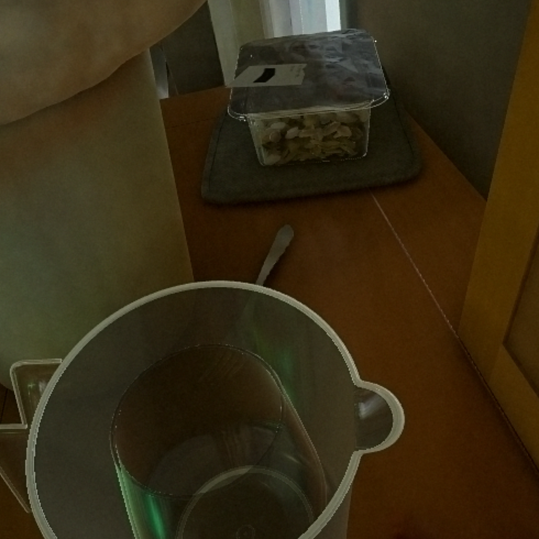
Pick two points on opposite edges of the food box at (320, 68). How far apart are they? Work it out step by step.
True size ≈ 13.9 cm
Edges: (234, 79), (379, 62)
Apparent size = √((379 − 234)² + (79 − 62)²) = 146 px
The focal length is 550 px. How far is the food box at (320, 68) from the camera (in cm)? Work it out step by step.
Depth = focal length × true size / apparent size = 550 × 13.9 / 146 = 52.4 cm
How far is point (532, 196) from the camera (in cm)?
26.1
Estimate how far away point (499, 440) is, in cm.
31.7
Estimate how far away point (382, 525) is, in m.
0.29
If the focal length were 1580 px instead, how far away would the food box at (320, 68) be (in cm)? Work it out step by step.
Depth = focal length × true size / apparent size = 1580 × 13.9 / 146 = 150.4 cm
